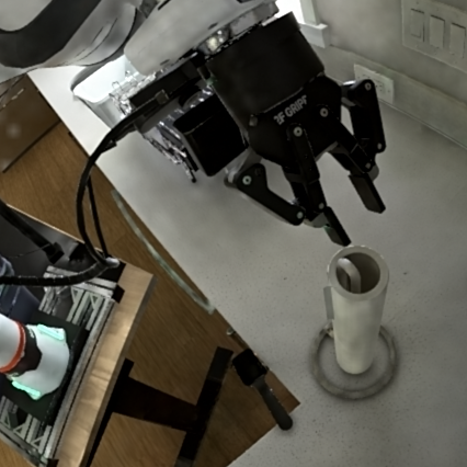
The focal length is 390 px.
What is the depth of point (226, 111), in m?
0.70
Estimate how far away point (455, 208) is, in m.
0.69
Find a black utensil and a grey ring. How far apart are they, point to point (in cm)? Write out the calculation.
Black utensil: at (250, 366), depth ~ 65.0 cm
Grey ring: at (320, 335), depth ~ 63.9 cm
Difference across the image ~ 12.9 cm
Depth difference = 65.0 - 63.9 = 1.1 cm
Distance = sqrt(difference across the image**2 + depth difference**2) = sqrt(12.9**2 + 1.1**2) = 12.9 cm
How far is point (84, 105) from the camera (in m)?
1.24
